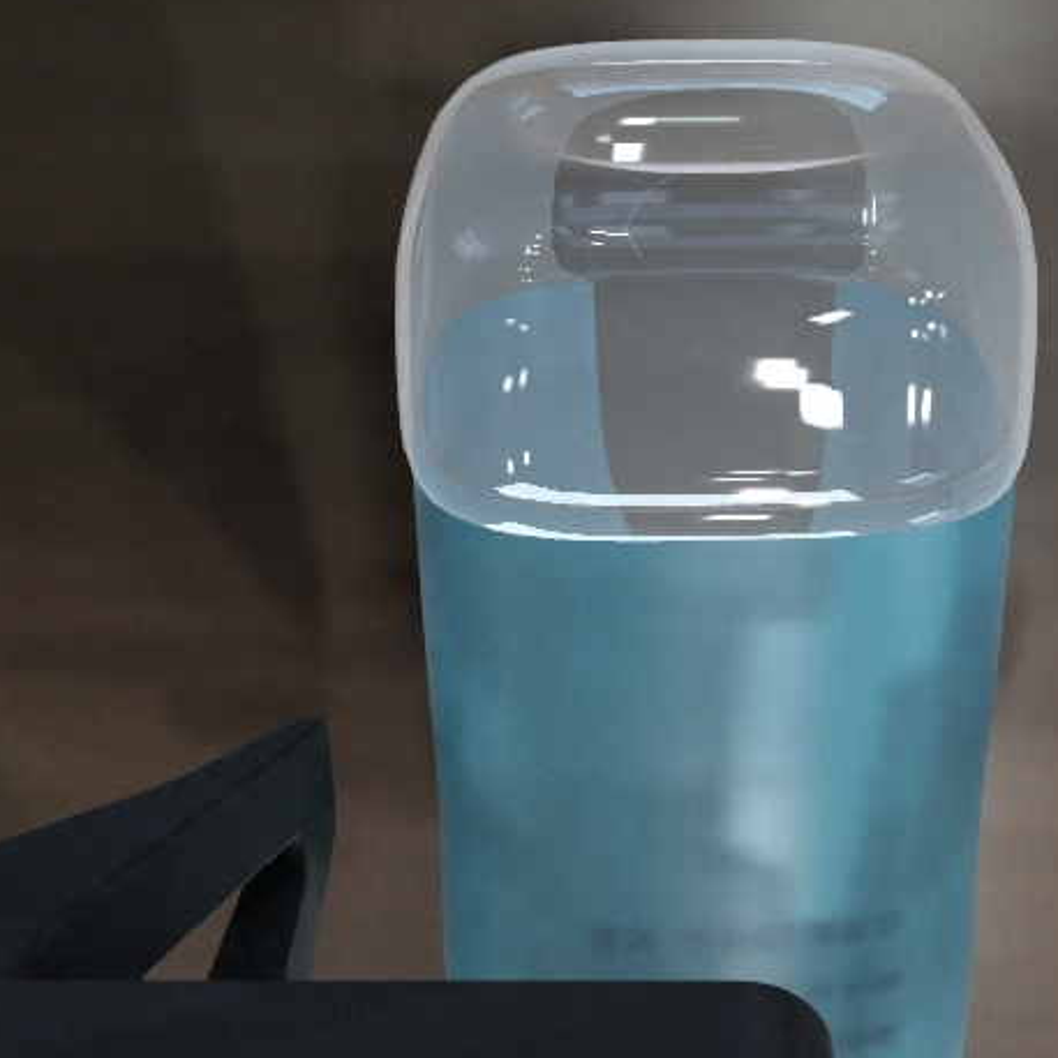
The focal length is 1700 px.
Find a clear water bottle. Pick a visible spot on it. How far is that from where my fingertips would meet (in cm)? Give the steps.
Where the fingertips would meet: at (734, 768), depth ≈ 18.8 cm
Clear water bottle: at (643, 765), depth ≈ 14.1 cm
Forward = object depth - fingertip depth = 14.1 - 18.8 = -4.7 cm
Right of the fingertips ≈ -0.9 cm
Down from the fingertips ≈ -0.8 cm
Distance = √(forward² + right² + down²) = √((-4.7)² + (-0.9)² + (-0.8)²) = 4.9 cm
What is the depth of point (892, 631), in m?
0.136
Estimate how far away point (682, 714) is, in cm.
13.9
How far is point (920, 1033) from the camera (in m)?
0.160
